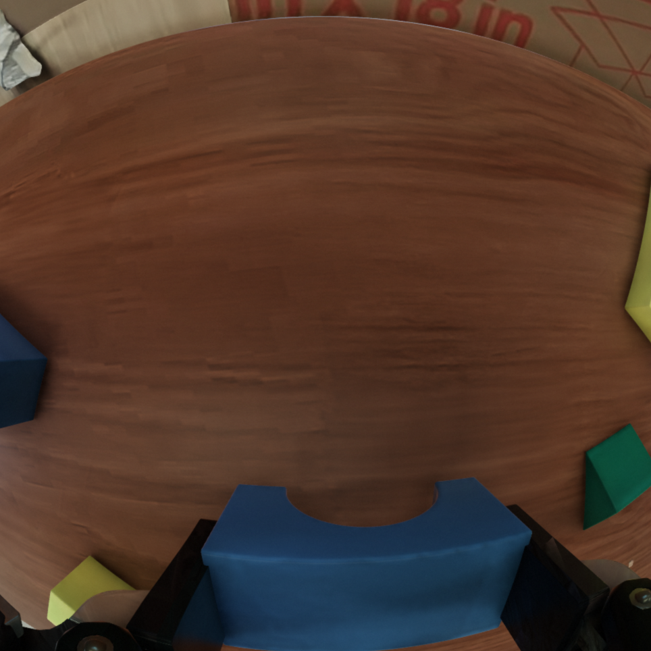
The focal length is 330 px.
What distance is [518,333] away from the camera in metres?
0.095

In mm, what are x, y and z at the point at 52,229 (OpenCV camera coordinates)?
(-108, -38, 96)

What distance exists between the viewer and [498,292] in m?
0.096

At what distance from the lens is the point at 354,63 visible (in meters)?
0.099

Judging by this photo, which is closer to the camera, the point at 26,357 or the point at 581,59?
the point at 26,357

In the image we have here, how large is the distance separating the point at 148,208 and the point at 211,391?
6.5 cm

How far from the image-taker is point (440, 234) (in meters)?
0.096

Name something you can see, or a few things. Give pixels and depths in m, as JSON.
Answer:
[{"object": "blue arch block", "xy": [278, 583], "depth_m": 0.044}, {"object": "green block", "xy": [618, 481], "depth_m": 0.079}]

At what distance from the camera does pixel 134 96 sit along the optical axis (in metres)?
0.099

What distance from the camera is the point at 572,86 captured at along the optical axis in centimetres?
10.0

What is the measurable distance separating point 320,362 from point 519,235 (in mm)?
79

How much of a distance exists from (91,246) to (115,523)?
0.103m

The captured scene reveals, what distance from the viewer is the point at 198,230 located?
0.316 ft

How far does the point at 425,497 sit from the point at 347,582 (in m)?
0.057

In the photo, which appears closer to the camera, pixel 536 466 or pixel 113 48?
pixel 536 466

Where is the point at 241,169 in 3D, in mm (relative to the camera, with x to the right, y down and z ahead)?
(-27, -51, 97)

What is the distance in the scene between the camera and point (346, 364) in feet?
0.311
